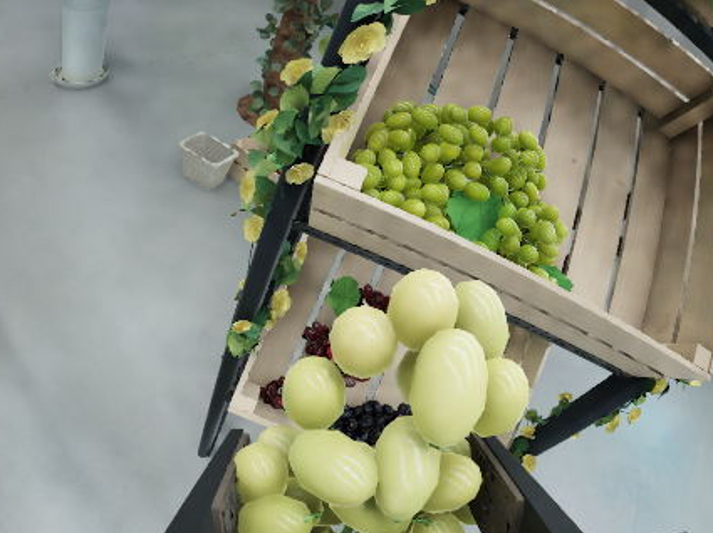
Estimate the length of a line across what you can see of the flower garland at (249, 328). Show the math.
True span ≈ 10.8 cm
Endpoints: (231, 352), (281, 289)
Span in the image = √((281 - 231)² + (352 - 289)²) = 80 px
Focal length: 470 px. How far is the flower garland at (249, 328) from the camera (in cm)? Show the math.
Distance from the camera = focal length · true span / span in the image = 470 · 10.8 / 80 = 63.5 cm
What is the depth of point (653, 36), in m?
0.392
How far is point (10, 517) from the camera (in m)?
0.820
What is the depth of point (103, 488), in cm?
94.2
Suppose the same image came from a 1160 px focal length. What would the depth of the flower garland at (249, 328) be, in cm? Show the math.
Distance from the camera = focal length · true span / span in the image = 1160 · 10.8 / 80 = 156.6 cm
